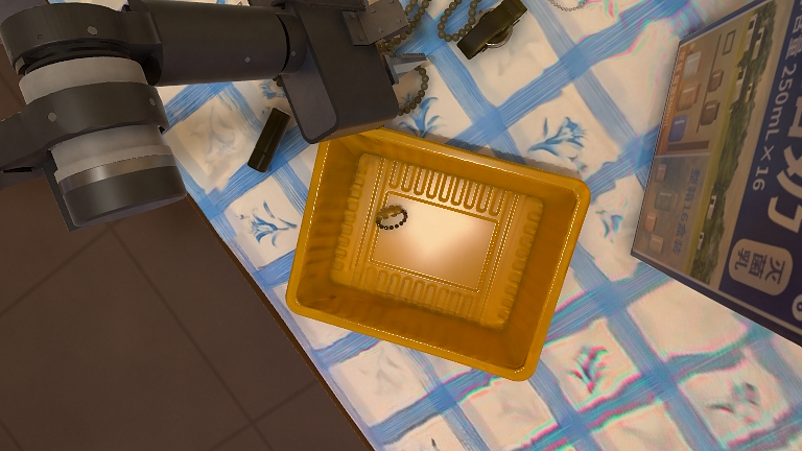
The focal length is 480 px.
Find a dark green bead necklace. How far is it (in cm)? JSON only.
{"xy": [446, 39], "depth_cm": 52.8}
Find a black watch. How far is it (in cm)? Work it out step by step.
Location: (493, 20)
Edge pixels: (477, 18), (508, 39)
Size in the image = √((508 - 477)² + (39 - 18)²) = 37 px
Physical size ≈ 4.0 cm
Depth = focal length × physical size / size in the image = 480 × 4.0 / 37 = 51.9 cm
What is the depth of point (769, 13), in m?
0.35
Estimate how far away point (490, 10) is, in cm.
51.8
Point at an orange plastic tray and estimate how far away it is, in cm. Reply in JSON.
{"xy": [485, 214], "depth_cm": 54.9}
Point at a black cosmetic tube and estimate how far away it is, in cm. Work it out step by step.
Location: (277, 120)
Edge pixels: (264, 152), (282, 110)
Size in the image = √((282 - 264)² + (152 - 110)²) = 46 px
Physical size ≈ 5.2 cm
Depth = focal length × physical size / size in the image = 480 × 5.2 / 46 = 54.3 cm
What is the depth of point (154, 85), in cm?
28.1
